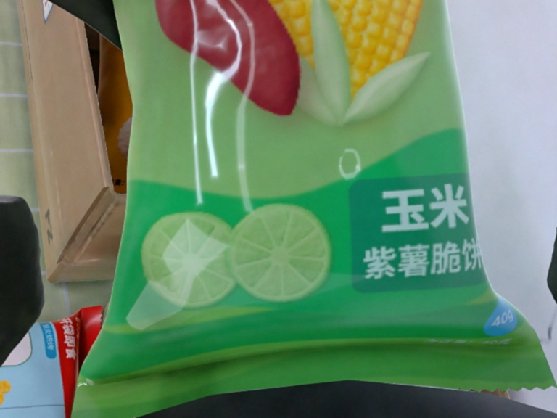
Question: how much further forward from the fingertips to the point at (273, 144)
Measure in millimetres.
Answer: 32 millimetres.

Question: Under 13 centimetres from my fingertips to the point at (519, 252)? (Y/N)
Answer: N.

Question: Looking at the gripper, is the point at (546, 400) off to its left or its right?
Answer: Right.

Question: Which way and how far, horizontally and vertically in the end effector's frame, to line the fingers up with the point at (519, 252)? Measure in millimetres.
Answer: 136 millimetres to the right / 108 millimetres down.

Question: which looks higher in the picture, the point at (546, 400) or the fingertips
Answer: The fingertips.

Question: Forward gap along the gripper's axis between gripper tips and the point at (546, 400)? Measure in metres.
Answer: 0.173 metres.

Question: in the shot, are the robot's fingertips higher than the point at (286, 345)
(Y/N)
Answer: Y.

